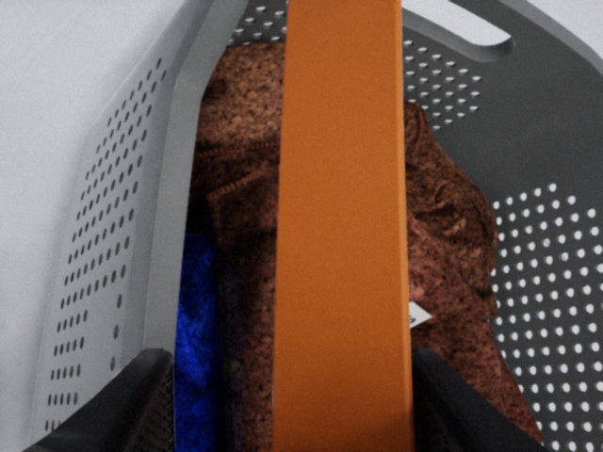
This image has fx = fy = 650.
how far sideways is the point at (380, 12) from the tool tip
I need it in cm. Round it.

Around 2 cm right.

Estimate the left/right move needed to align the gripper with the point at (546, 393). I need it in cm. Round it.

I'd say 15 cm right.

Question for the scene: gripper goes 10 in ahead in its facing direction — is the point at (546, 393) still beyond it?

No.

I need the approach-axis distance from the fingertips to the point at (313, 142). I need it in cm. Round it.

2 cm from the fingertips.

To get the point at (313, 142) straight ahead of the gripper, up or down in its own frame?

Shift up.

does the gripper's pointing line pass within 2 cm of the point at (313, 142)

No.

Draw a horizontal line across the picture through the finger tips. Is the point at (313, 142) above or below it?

In the picture, the point at (313, 142) is above the finger tips.

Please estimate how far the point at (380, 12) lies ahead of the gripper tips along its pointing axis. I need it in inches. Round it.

The point at (380, 12) is 1 in ahead.

